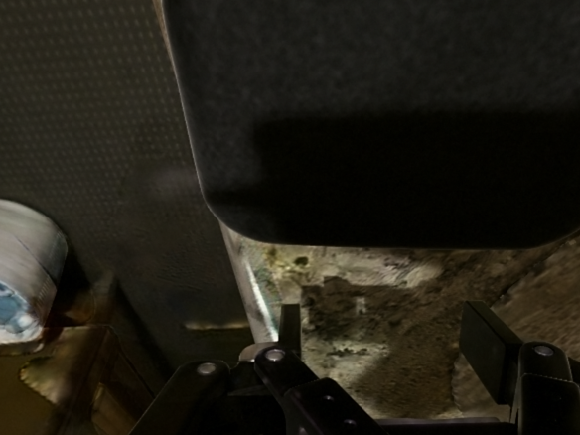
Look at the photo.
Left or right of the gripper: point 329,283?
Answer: Left.
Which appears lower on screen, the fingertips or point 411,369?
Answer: Point 411,369.
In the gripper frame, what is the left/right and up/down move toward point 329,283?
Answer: 15 mm to the left, then 12 mm down.
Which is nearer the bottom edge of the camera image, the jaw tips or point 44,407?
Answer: Point 44,407.
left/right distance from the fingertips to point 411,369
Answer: 51 mm to the right.
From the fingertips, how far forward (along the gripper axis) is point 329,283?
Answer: Approximately 72 mm.
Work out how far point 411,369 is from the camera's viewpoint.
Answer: Approximately 311 mm.
